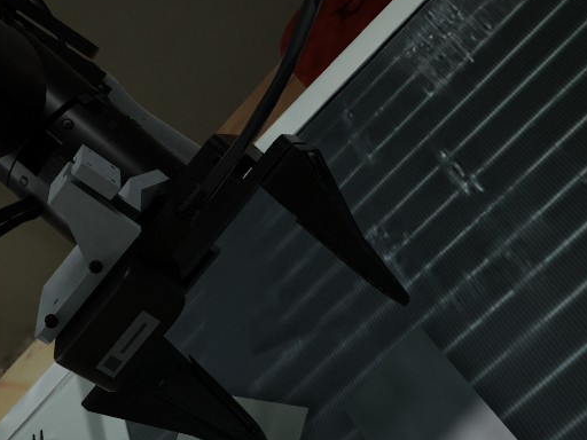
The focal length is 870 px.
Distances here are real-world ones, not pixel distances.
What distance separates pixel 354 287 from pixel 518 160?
105 mm

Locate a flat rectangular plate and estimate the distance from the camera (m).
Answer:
[424,401], 0.384 m

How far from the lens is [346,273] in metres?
0.457

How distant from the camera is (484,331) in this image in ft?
1.256

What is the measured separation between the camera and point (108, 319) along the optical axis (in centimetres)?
27.7

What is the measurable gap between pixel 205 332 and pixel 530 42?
245mm

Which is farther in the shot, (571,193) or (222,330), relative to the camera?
(222,330)

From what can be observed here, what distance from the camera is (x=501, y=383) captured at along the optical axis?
0.366 m

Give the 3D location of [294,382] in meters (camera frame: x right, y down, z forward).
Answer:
(0.000, 0.084, 0.449)

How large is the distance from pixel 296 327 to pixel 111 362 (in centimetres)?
19.3

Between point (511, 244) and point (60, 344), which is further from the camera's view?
point (511, 244)

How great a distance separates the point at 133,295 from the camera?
275 millimetres

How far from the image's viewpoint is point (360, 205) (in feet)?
1.550

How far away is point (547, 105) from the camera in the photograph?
16.32 inches

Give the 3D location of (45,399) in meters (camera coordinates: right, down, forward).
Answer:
(-0.170, 0.123, 0.598)

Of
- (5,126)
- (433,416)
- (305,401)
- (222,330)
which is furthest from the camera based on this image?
(222,330)

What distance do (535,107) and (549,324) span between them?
0.114 meters

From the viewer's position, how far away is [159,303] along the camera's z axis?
0.279 m
